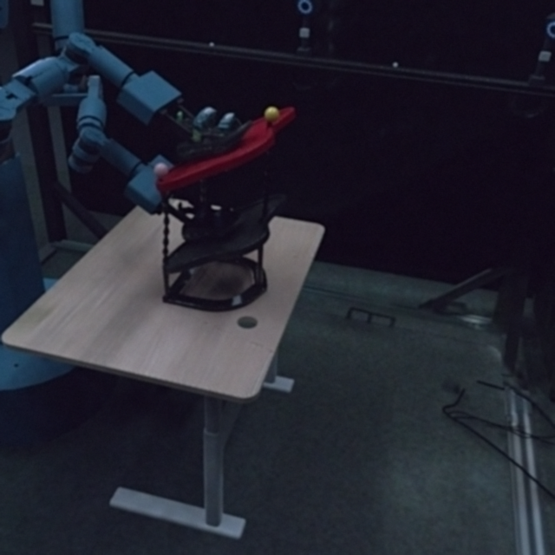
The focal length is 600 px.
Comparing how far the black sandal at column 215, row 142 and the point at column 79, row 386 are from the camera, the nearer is the black sandal at column 215, row 142.
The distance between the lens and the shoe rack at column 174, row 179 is 4.2 ft.
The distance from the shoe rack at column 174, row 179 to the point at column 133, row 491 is 3.1 ft.
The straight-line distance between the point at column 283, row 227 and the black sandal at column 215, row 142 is 1.9 ft.
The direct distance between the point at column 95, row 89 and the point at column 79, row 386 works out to 2.8 ft.
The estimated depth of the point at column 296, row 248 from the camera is 5.7 ft.
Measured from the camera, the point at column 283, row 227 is 6.0 ft away.
